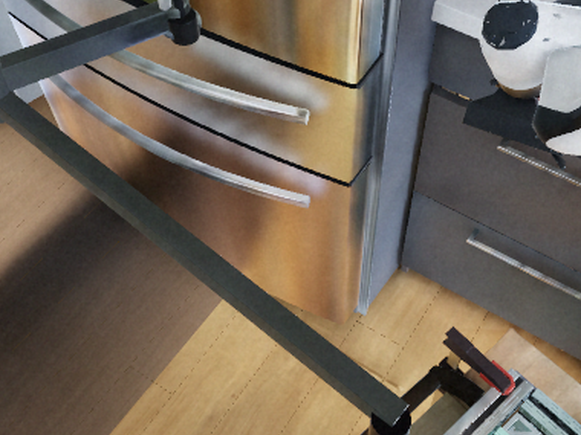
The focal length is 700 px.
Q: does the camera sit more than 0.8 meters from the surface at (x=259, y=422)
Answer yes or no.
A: yes
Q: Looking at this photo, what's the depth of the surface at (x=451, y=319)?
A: 1.80 meters
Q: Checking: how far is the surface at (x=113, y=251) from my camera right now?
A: 1.97 meters
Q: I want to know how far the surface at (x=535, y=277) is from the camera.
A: 1.46 meters
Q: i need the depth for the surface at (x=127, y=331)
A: 1.82 meters
